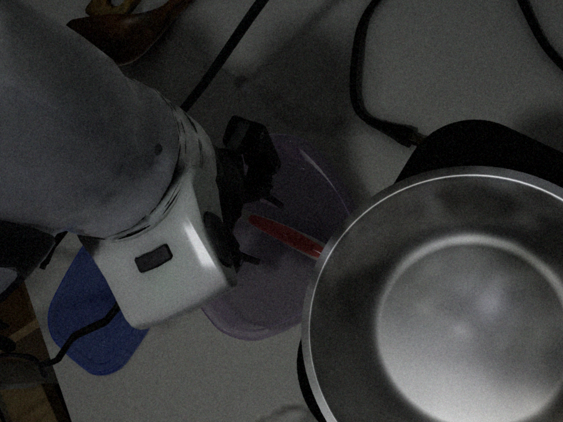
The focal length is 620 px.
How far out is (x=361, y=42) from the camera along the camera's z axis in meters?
0.60

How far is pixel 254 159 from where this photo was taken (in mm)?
493

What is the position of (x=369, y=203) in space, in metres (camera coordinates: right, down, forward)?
(0.038, -0.003, 0.271)

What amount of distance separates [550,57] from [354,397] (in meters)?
0.39

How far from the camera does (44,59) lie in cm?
23.1

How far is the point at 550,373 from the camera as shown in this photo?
26.1cm

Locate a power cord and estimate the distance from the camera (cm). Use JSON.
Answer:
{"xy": [407, 138], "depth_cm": 54.7}

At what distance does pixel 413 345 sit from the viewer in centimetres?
28.3

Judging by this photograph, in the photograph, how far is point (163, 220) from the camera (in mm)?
326

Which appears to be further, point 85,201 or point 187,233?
point 187,233

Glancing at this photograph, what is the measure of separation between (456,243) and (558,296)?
4.7cm

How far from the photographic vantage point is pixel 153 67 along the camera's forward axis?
682 millimetres

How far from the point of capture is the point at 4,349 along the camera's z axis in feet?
1.51

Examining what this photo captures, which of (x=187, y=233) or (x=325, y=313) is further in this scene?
(x=187, y=233)

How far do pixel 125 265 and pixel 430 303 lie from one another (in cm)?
16.0

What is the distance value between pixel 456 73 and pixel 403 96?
0.162ft

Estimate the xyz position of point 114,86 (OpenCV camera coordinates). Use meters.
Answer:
(-0.072, -0.054, 0.270)
